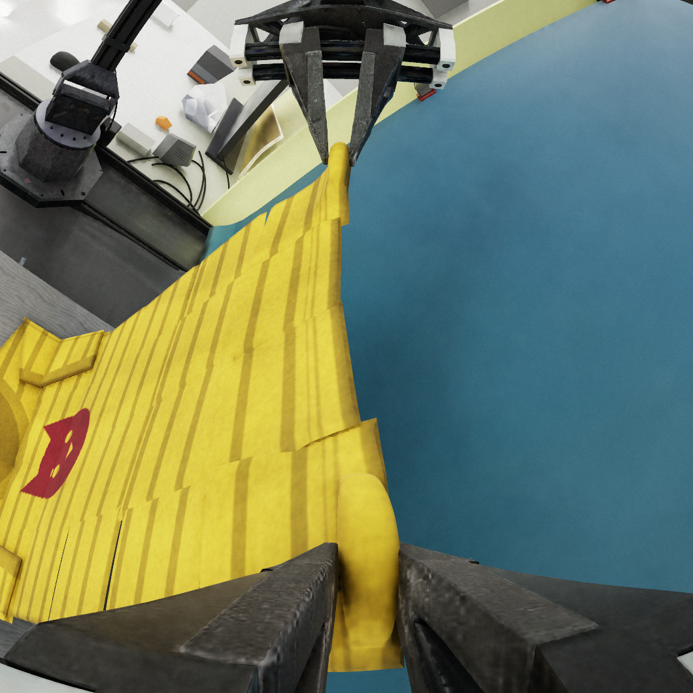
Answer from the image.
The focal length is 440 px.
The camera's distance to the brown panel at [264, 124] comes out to 1263 mm.
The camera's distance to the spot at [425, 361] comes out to 394 mm.
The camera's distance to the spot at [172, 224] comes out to 824 mm.
